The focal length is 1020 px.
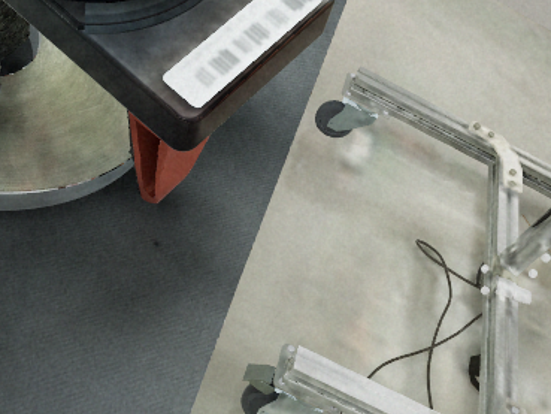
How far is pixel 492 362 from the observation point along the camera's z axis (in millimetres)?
1475

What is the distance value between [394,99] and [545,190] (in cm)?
33.0

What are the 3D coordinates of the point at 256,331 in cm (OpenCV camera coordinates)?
(-2.9, 18.4, 151.2)

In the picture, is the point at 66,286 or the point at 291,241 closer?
the point at 66,286

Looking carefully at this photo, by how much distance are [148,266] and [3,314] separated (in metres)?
0.05

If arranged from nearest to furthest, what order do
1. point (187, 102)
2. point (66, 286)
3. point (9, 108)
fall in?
1. point (187, 102)
2. point (66, 286)
3. point (9, 108)

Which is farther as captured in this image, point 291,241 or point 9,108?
point 291,241

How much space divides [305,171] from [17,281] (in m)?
1.55

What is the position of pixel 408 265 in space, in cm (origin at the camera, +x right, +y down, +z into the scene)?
(22.9, 10.0, 176.4)

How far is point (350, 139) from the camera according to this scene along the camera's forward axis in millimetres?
1929

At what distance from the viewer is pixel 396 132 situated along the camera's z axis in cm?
201.3

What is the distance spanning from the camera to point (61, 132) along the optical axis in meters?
0.29

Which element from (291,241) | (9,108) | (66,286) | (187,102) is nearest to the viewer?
(187,102)

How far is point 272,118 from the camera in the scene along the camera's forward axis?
0.35 m

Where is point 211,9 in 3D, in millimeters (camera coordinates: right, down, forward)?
(-14, -42, 216)

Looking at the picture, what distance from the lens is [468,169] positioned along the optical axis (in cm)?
203.7

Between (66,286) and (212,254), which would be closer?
(66,286)

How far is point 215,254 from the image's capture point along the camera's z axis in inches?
11.72

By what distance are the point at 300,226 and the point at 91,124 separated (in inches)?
55.65

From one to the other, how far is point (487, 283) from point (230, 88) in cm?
146.2

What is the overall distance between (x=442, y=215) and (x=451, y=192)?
8.2 cm

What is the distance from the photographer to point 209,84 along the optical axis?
20.7 centimetres

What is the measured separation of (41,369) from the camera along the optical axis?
24.6 centimetres
